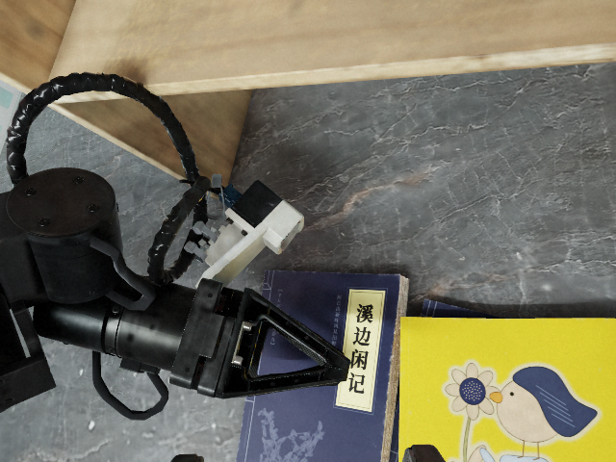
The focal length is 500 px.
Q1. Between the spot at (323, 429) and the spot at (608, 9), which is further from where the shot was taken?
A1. the spot at (323, 429)

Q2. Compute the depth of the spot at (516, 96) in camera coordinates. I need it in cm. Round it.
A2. approx. 41 cm

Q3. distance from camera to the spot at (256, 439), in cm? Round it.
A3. approx. 42 cm

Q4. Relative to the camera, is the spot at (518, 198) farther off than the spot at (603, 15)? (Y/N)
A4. Y

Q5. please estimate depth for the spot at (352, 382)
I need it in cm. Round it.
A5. approx. 39 cm

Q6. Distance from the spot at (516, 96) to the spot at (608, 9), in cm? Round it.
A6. approx. 24 cm

